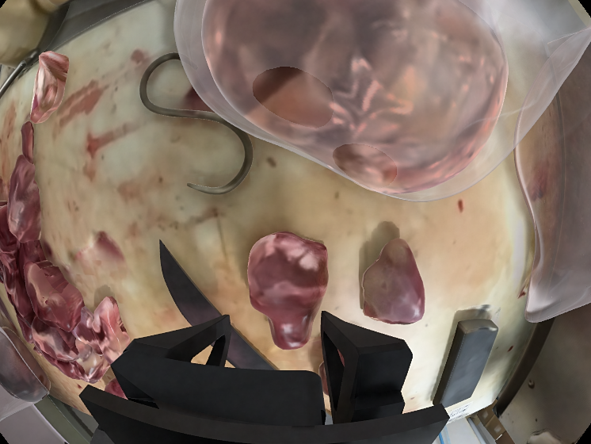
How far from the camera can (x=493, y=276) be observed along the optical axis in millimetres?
165

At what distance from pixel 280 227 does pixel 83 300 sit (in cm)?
20.0

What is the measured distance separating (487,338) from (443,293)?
78mm

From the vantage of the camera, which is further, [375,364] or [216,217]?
[216,217]

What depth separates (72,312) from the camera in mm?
145

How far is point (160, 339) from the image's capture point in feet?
0.258

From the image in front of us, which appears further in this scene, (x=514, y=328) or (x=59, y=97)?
(x=514, y=328)

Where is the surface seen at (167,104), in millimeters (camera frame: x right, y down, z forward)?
(-82, -76, 133)

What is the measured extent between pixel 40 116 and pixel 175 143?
0.144 meters

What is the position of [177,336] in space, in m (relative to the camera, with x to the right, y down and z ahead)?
(-0.048, 0.047, 0.086)

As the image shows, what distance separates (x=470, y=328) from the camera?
159 mm

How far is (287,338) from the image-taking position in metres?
0.142

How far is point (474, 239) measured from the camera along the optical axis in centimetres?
15.7

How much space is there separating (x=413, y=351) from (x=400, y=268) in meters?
0.102

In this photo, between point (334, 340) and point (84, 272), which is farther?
point (84, 272)

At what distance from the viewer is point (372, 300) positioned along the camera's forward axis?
0.149m

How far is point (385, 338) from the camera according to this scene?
0.258 feet
